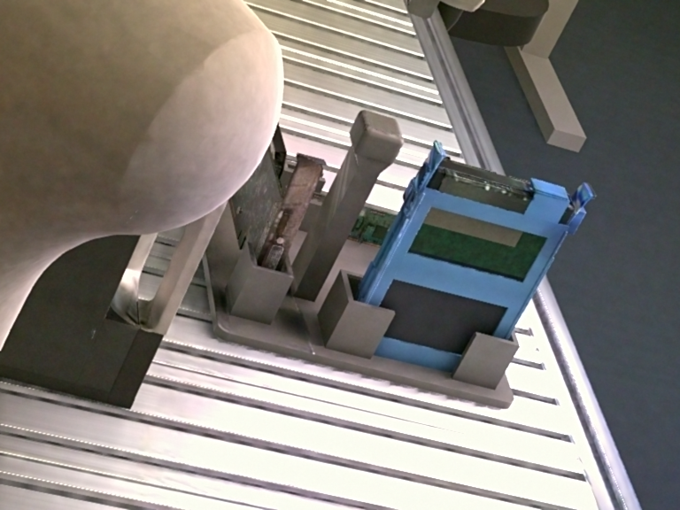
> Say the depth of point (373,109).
5.6 ft
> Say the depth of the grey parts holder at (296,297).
4.6 ft
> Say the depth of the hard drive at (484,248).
4.4 ft
